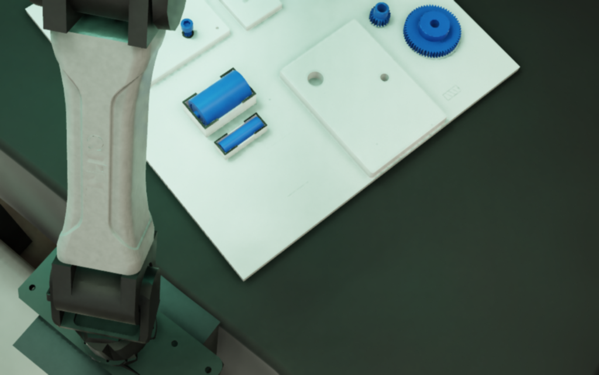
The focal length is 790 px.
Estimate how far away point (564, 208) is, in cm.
81.7
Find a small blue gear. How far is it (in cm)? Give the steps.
Location: (382, 14)
Endpoints: (376, 25), (384, 3)
Span in the image = √((384 − 376)² + (25 − 3)²) = 23 px
True span ≈ 2.6 cm
Depth = focal length × true span / span in the image = 790 × 2.6 / 23 = 89.3 cm
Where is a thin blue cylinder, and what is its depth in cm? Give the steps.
Location: (236, 136)
Endpoints: (221, 148), (261, 120)
Span in the image = √((261 − 221)² + (148 − 120)²) = 49 px
True span ≈ 5.0 cm
Depth = focal length × true span / span in the image = 790 × 5.0 / 49 = 80.6 cm
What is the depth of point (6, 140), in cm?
80.8
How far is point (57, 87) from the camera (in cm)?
83.2
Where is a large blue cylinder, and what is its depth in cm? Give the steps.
Location: (217, 95)
Endpoints: (195, 114), (246, 80)
Span in the image = √((246 − 195)² + (114 − 80)²) = 61 px
True span ≈ 6.1 cm
Depth = focal length × true span / span in the image = 790 × 6.1 / 61 = 79.0 cm
